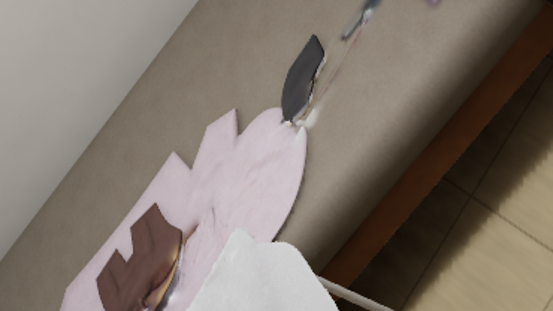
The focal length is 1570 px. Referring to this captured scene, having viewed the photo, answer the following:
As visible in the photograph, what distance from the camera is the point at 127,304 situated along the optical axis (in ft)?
14.566

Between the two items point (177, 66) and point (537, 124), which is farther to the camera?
point (177, 66)

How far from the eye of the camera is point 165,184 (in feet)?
15.101

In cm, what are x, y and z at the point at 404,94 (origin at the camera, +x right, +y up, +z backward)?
(32.7, 15.5, -403.9)

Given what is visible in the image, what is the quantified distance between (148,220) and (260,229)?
0.472m

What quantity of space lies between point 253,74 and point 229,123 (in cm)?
16.8

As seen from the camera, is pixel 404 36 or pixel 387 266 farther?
pixel 387 266

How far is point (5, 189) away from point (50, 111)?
318 mm

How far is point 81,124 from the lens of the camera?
16.625ft

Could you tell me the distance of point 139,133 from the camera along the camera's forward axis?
4.844 metres

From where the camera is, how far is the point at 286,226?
164.51 inches

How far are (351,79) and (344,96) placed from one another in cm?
4.8

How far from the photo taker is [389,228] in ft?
14.034

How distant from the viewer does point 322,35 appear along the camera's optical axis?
436.8 cm

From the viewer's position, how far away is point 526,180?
14.300ft

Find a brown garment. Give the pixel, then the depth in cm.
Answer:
(151,277), 442.8 cm

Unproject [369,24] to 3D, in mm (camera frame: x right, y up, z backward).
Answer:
(251, 352, -4236)
